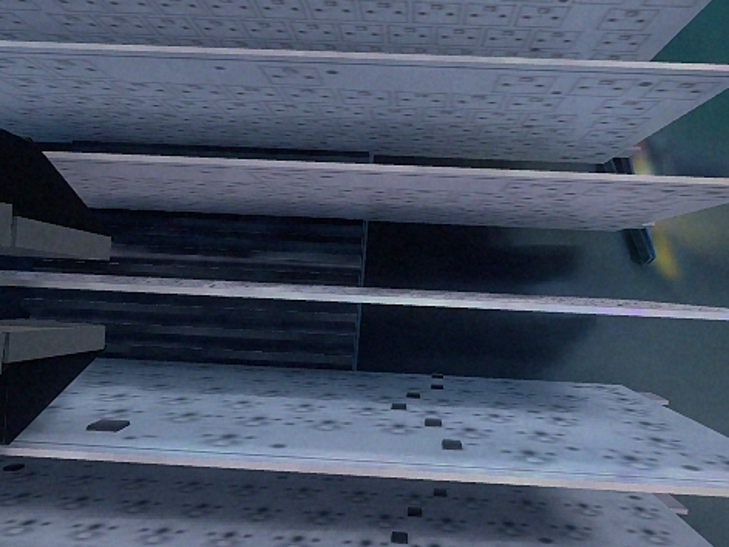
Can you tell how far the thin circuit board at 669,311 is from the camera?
Depth: 0.130 meters.
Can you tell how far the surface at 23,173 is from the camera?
Depth: 0.122 meters.
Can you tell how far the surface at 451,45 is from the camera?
Depth: 0.242 meters.
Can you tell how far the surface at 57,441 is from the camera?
Depth: 0.132 meters.
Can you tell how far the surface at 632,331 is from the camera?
Depth: 0.265 meters.
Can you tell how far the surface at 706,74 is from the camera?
Depth: 0.163 meters.
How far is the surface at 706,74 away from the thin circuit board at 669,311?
Close to 0.077 meters.
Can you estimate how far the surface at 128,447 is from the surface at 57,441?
About 0.017 meters.
